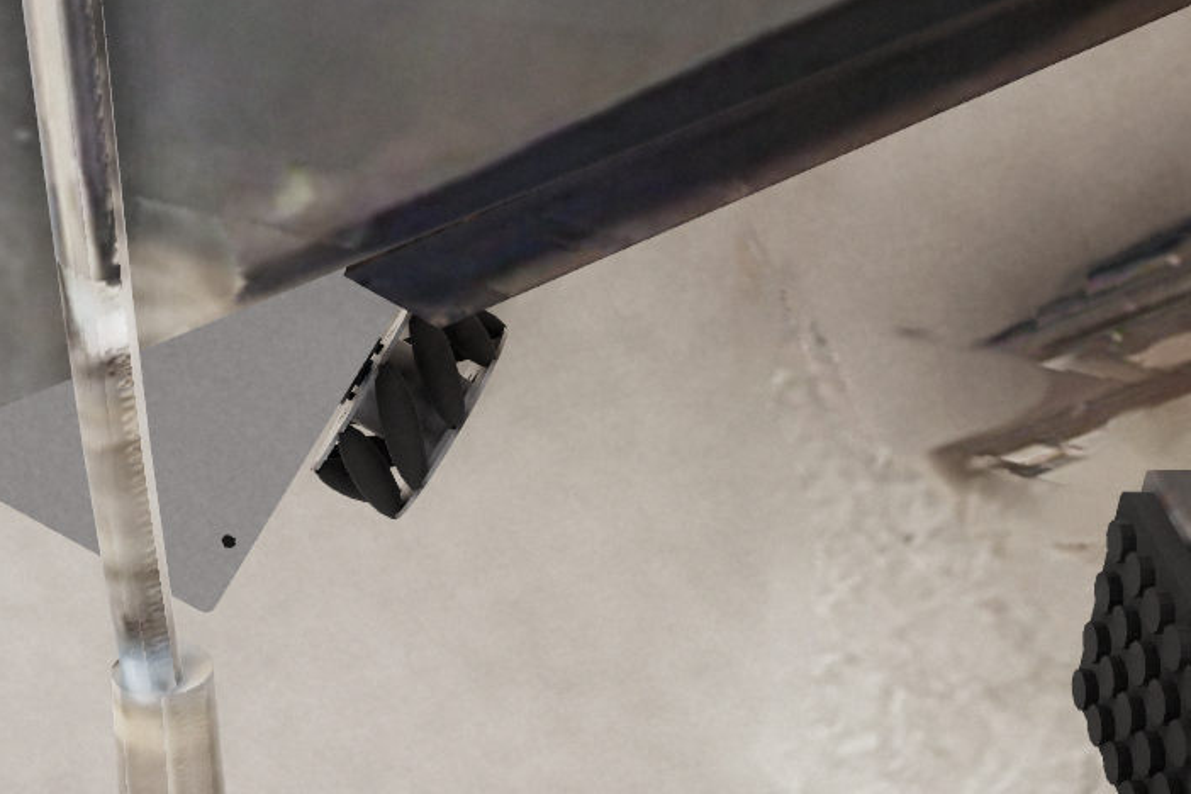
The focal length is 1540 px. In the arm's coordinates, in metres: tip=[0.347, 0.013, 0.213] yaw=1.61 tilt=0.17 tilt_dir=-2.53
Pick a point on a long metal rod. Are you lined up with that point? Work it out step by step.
Long metal rod: at (85, 223)
Spot straight below the gripper: (589, 108)
Gap right in the picture ≈ -0.081 m
Gap up in the picture ≈ -0.016 m
Picture right, in the arm's axes = (cos(yaw), sin(yaw)) = (cos(1.61), sin(1.61)) = (-0.039, 0.999)
Picture up, in the arm's axes = (-sin(yaw), cos(yaw)) = (-0.999, -0.039)
Move = gap right × picture right + gap up × picture up = -0.081 × (-0.039, 0.999) + (-0.016) × (-0.999, -0.039) = (0.019, -0.080) m
New position = tip + move = (0.347, 0.013) + (0.019, -0.080) = (0.366, -0.067) m
Length of the move = √(0.019² + (-0.080)²) = 0.082 m
Lined up (within 0.02 m)? 0.082 ≥ 0.02, so no
